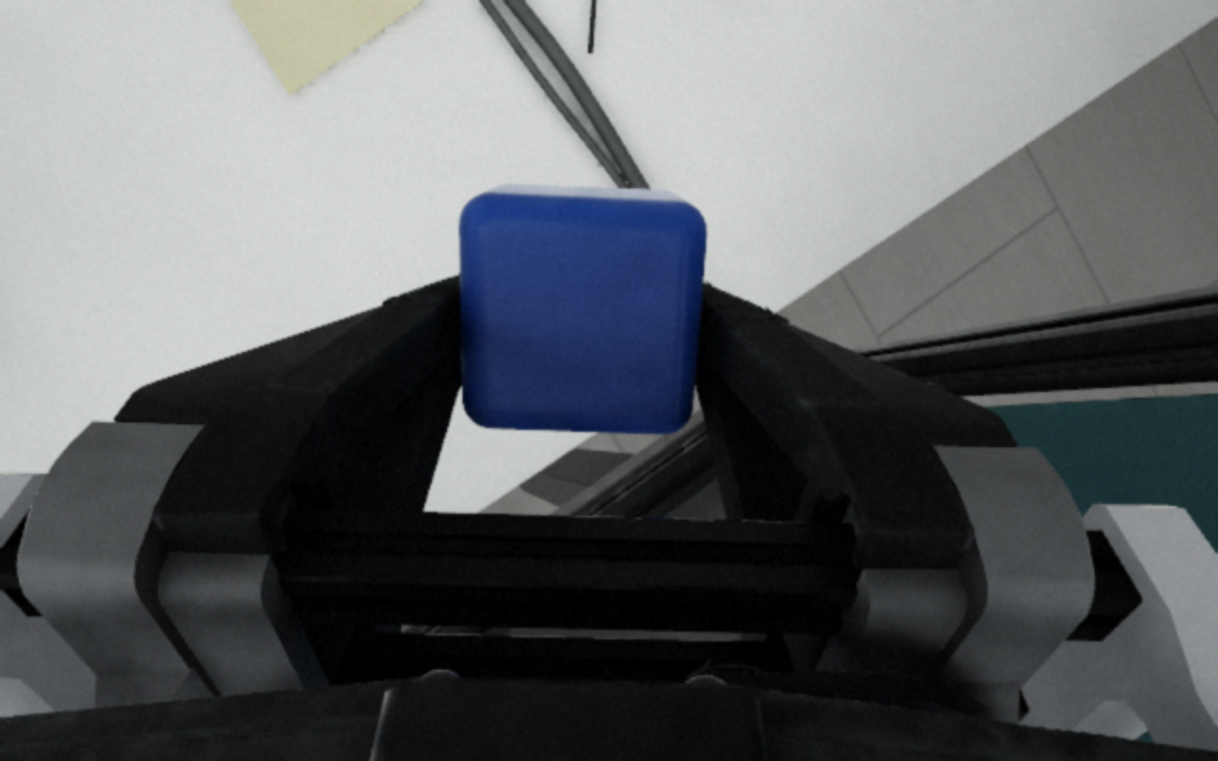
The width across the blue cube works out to 4.4 centimetres.
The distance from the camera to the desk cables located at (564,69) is 37.8 centimetres.
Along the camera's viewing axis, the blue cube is 13.2 centimetres out.
